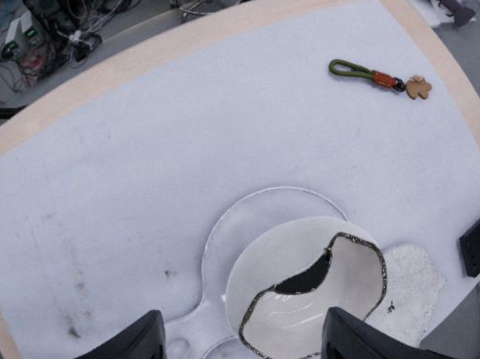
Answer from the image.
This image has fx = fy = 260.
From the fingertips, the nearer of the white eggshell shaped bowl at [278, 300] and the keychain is the white eggshell shaped bowl.
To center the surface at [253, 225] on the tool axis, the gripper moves 1.9 centimetres right and 4.9 centimetres down.
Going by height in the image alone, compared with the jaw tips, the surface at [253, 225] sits higher.
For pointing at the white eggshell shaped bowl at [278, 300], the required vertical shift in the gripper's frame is down.
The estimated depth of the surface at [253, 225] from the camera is 26.1 centimetres.
